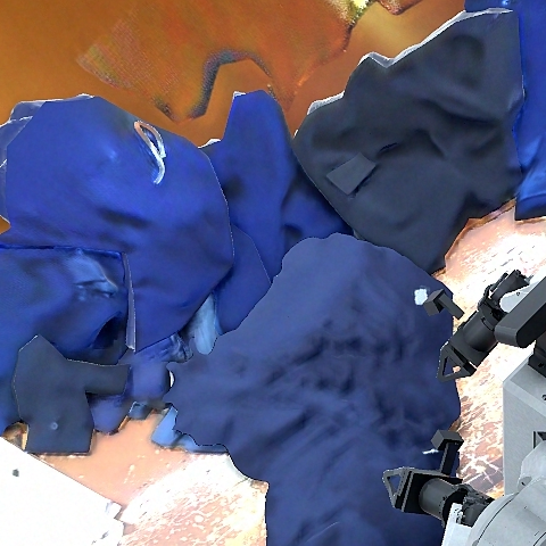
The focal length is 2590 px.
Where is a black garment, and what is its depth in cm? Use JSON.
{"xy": [462, 82], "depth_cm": 472.4}
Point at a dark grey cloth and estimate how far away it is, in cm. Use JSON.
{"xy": [68, 412], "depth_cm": 442.5}
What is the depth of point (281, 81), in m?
4.887
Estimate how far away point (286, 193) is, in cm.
462.0
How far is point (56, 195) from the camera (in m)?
4.538
